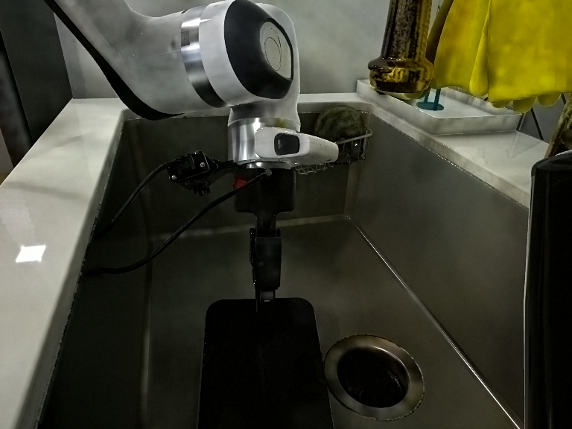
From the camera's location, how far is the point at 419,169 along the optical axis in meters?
0.554

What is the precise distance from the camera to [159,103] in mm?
394

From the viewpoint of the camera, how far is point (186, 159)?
1.170 feet

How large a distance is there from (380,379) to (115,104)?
1.844 ft

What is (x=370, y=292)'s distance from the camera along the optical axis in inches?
23.91

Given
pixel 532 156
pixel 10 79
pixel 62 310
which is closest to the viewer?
pixel 62 310

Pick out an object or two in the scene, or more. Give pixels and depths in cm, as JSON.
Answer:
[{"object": "wire sink caddy", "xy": [366, 128], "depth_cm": 67.8}, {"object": "white tray", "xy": [480, 118], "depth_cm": 53.2}]

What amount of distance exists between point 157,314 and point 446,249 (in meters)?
0.404

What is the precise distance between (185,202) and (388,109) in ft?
1.251

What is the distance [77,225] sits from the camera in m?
0.298

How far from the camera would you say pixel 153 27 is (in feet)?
1.203

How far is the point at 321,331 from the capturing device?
0.538 metres

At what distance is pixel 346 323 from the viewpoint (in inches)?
21.75

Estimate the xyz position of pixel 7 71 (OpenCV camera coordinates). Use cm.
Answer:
(-44.5, -22.8, 61.7)

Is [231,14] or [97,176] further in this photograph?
[97,176]

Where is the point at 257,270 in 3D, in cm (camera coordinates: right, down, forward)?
(-3.0, 5.9, 40.8)

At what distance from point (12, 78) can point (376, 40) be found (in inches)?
24.42

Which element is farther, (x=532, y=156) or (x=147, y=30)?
(x=532, y=156)
